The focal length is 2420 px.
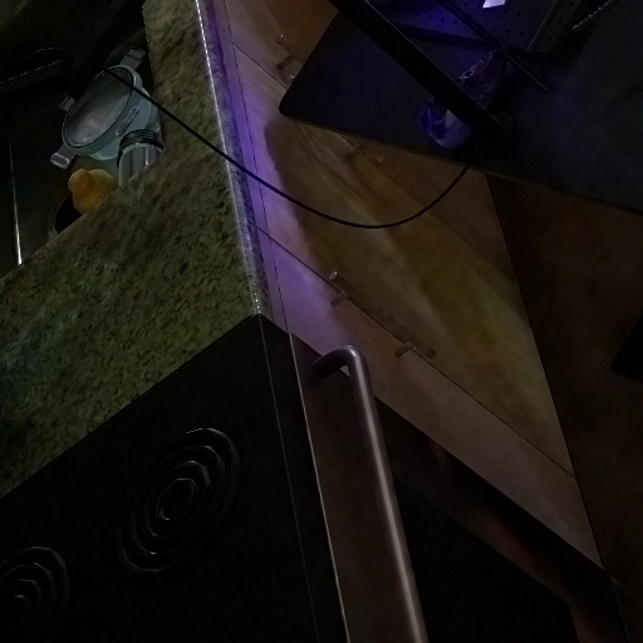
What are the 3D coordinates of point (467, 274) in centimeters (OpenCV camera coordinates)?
(20.9, -6.7, 344.8)

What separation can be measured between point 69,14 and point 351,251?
0.629m

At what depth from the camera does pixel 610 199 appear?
8.442 feet

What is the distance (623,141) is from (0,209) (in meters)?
1.153

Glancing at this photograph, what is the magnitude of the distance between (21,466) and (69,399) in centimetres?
9.6

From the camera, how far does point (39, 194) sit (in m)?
3.468

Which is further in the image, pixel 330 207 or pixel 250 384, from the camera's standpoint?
pixel 330 207

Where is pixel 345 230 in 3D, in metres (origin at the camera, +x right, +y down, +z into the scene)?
(0.032, -0.119, 3.159)

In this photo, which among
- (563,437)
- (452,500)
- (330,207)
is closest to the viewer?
(452,500)

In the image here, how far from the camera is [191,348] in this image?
2739 millimetres

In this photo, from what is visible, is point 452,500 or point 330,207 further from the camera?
point 330,207

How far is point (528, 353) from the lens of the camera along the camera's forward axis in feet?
11.348

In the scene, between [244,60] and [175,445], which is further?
[244,60]

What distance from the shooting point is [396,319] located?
311.7 cm

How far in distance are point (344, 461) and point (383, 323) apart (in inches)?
19.42

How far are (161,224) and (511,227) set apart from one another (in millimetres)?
1061

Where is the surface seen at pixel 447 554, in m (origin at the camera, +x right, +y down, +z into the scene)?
(0.140, 0.258, 2.681)

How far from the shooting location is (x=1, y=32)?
3.469 meters

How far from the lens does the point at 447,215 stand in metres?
3.530

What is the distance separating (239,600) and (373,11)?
65.5 cm

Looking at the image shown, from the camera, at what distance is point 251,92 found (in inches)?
125.06

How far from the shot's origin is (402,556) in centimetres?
242.2

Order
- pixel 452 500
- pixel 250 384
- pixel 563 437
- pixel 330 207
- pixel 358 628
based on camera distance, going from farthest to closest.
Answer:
1. pixel 563 437
2. pixel 330 207
3. pixel 452 500
4. pixel 250 384
5. pixel 358 628
